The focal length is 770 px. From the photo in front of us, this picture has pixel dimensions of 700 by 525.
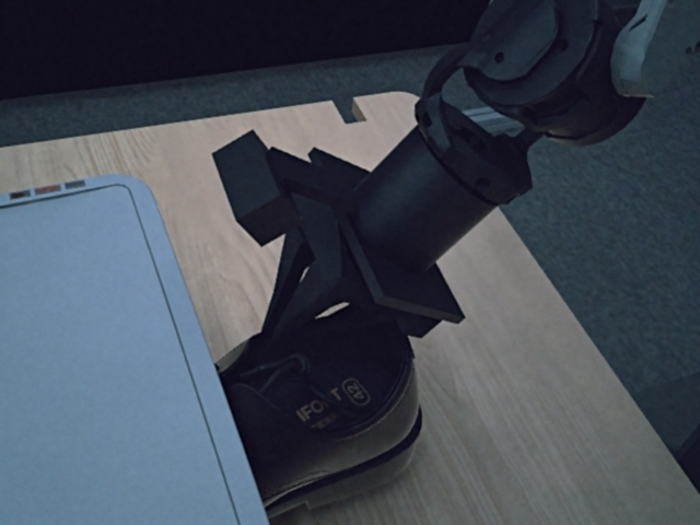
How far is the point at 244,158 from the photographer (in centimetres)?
33.8

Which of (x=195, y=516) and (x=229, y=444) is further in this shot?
(x=229, y=444)

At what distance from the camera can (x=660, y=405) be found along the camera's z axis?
3.189 ft

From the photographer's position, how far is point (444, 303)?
393 mm

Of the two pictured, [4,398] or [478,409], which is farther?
[478,409]

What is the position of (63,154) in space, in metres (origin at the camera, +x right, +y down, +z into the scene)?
(-0.250, -0.094, 0.672)

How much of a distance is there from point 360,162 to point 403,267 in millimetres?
333

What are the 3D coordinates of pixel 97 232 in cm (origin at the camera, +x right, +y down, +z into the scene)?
(-12.2, -1.5, 37.3)

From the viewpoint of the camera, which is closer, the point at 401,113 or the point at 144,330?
the point at 144,330

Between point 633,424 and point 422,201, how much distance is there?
0.280m

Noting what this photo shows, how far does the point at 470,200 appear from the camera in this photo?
1.186 feet

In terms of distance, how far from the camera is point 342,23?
1.946 m

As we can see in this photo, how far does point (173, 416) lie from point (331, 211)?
0.442 feet

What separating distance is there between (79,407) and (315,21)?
1.744 meters

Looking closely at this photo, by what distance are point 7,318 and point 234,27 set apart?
5.273ft

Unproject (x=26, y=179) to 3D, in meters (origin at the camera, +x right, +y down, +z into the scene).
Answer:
(-0.271, -0.069, 0.646)

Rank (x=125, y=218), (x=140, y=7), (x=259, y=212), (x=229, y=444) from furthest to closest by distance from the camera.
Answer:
(x=140, y=7) → (x=125, y=218) → (x=259, y=212) → (x=229, y=444)

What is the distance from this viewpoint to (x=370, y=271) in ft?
1.191

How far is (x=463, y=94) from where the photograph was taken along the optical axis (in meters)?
2.030

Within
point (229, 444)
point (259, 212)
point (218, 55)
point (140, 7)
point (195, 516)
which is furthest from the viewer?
point (218, 55)

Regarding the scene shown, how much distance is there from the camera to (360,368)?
0.482m

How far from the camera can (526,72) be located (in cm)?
32.2

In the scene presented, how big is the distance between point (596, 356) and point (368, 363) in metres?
0.198
